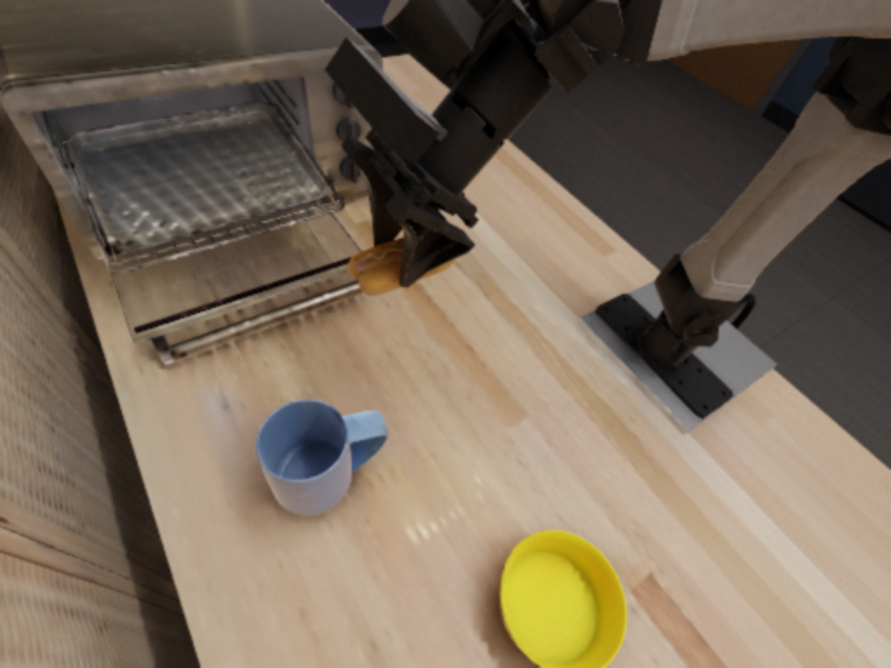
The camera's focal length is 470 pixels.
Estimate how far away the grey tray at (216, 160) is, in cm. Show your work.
Actual span ~ 25.3 cm
Edges: (88, 197), (295, 138)
Apparent span = sqrt((295 - 88)**2 + (197 - 138)**2) = 215 px
Depth = focal length * actual span / apparent span = 470 * 25.3 / 215 = 55.3 cm
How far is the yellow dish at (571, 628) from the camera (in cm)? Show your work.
Actual span ~ 11.4 cm
Edges: (499, 599), (624, 599)
Apparent span = 624 - 499 = 125 px
Depth = focal length * actual span / apparent span = 470 * 11.4 / 125 = 42.9 cm
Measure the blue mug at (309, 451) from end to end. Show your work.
Actual span ~ 9.4 cm
Edges: (275, 496), (339, 412)
Apparent span = sqrt((339 - 275)**2 + (496 - 412)**2) = 106 px
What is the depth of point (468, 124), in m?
0.337
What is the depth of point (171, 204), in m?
0.550
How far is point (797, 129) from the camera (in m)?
0.401
